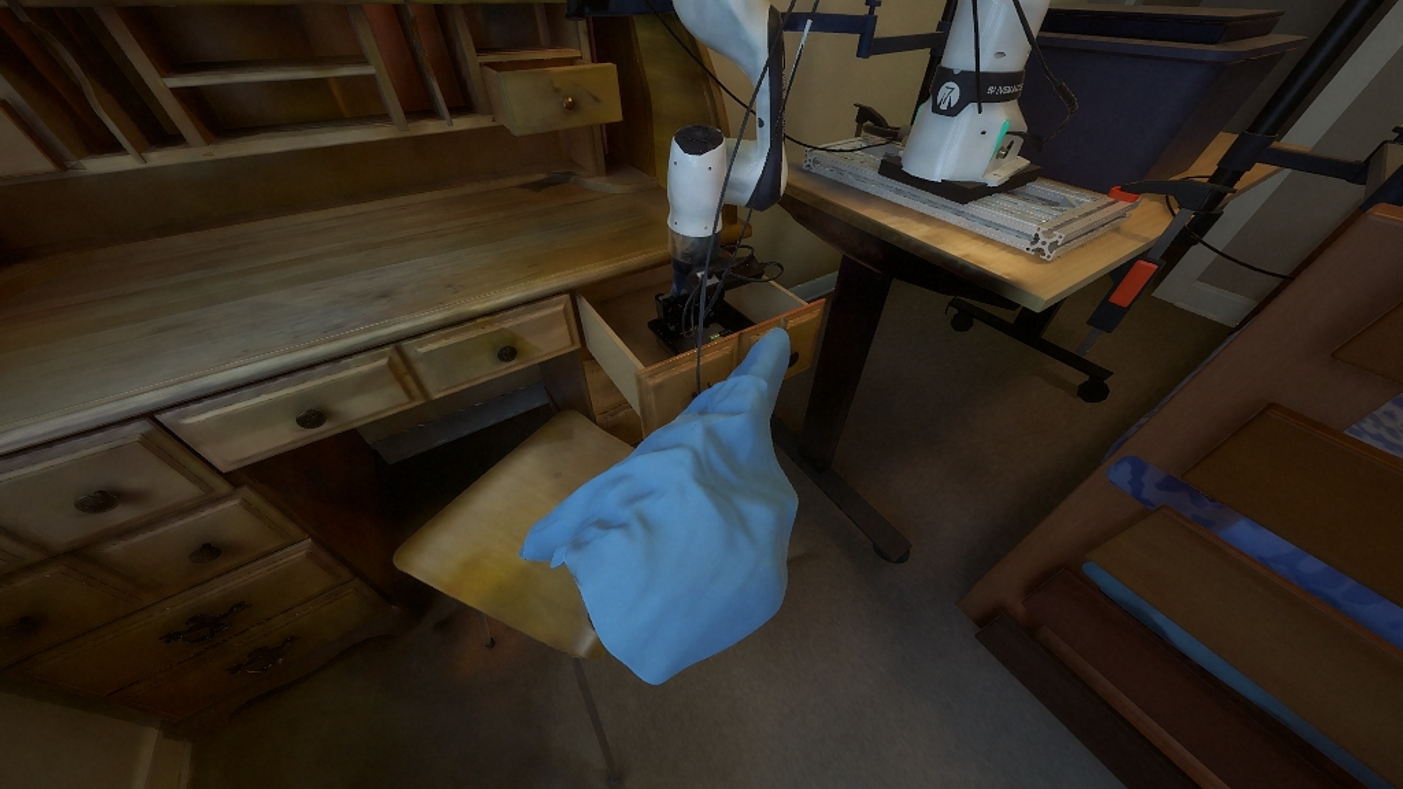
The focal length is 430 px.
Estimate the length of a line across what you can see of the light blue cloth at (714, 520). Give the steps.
True span: about 18.4 cm
Opposite edges: (646, 437), (782, 602)
Span in pixels = sqrt((782 - 646)^2 + (602 - 437)^2) = 214 px
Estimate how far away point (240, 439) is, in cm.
58.3
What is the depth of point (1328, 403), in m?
0.479
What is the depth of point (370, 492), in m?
1.108
